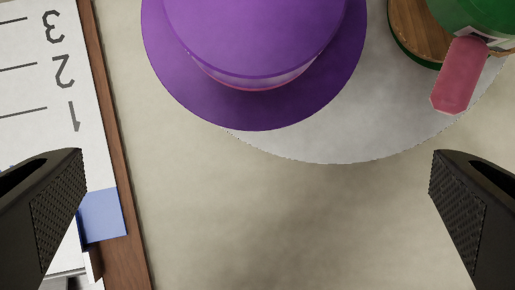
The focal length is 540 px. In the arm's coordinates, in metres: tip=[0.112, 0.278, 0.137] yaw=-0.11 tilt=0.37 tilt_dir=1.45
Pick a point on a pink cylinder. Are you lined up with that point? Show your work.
Pink cylinder: pixel (452, 82)
Going straight down, the gripper lands at: (254, 144)
Gap right in the picture ≈ 0.068 m
Gap up in the picture ≈ 0.025 m
Picture right, in the arm's axes = (cos(yaw), sin(yaw)) = (cos(-0.11), sin(-0.11)) = (0.994, -0.110)
Picture up, in the arm's axes = (-sin(yaw), cos(yaw)) = (0.110, 0.994)
Move = gap right · picture right + gap up · picture up = 0.068 · (0.994, -0.110) + 0.025 · (0.110, 0.994) = (0.070, 0.017) m
Target = tip + move = (0.112, 0.278) + (0.070, 0.017) = (0.182, 0.295) m
Length of the move = √(0.070² + 0.017²) = 0.072 m
Lined up (within 0.02 m)? 0.072 ≥ 0.02, so no
